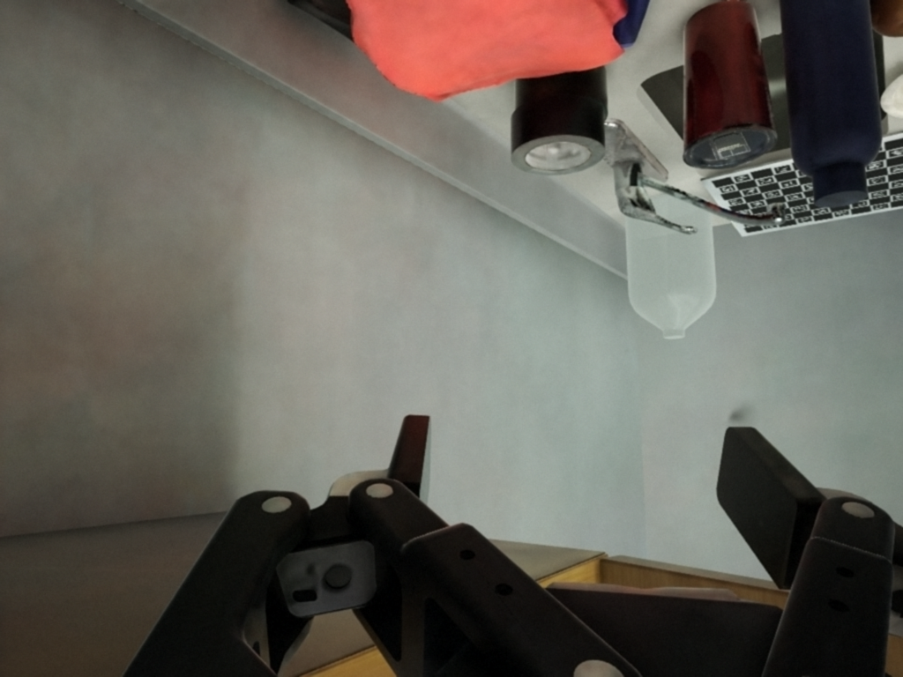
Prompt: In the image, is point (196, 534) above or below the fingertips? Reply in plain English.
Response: In the image, point (196, 534) is below the fingertips.

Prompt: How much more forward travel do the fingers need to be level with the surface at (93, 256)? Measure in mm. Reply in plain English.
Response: 287 mm along the approach axis.

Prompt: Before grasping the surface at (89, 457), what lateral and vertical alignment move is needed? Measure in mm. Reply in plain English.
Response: 294 mm left and 131 mm down.

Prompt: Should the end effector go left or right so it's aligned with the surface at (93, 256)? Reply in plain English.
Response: Left, judging by the image.

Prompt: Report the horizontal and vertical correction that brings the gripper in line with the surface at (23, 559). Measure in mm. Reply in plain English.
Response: I'd say 257 mm left and 126 mm down.

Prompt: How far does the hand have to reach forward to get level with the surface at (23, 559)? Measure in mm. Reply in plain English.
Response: 112 mm forward.

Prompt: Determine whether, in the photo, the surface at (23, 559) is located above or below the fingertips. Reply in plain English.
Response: The surface at (23, 559) appears below the fingertips in the photo.

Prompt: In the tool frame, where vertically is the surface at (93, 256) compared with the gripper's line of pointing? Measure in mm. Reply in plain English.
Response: Approximately 2 mm up.

